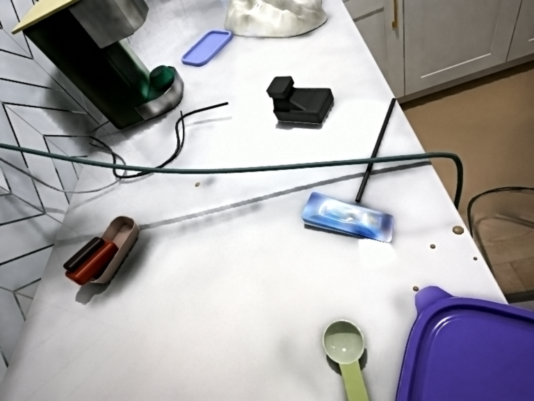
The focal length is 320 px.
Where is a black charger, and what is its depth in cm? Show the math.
Location: (292, 105)
Edges: (272, 97), (333, 102)
Apparent span = √((333 − 272)² + (102 − 97)²) = 61 px
Actual span ≈ 10.6 cm
Distance from the camera = focal length × actual span / apparent span = 320 × 10.6 / 61 = 55.6 cm
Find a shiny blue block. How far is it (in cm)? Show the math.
Location: (353, 216)
Edges: (305, 206), (393, 227)
Apparent span = √((393 − 305)² + (227 − 206)²) = 90 px
Actual span ≈ 11.4 cm
Distance from the camera = focal length × actual span / apparent span = 320 × 11.4 / 90 = 40.5 cm
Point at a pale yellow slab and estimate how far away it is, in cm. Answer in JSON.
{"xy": [39, 13], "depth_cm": 56.3}
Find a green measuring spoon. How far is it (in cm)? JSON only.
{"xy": [340, 336], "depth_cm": 33.6}
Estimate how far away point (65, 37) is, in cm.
58.4
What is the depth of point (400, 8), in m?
1.269
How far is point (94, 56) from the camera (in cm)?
61.5
